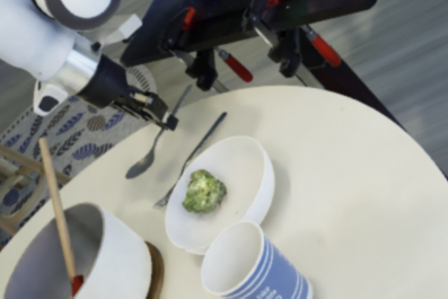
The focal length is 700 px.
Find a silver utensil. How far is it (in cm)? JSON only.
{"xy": [134, 169], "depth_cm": 111.1}
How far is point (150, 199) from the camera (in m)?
1.139
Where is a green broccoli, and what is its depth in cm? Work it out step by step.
Location: (207, 196)
Opposite edges: (188, 211), (214, 177)
Size in pixels = sqrt((214 - 188)**2 + (211 - 177)**2) = 43 px
True size ~ 6.1 cm
Depth = focal length * true size / size in pixels = 700 * 6.1 / 43 = 99.3 cm
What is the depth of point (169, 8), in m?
1.367
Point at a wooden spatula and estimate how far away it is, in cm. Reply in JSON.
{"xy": [68, 248], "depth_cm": 100.1}
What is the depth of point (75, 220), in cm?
104.7
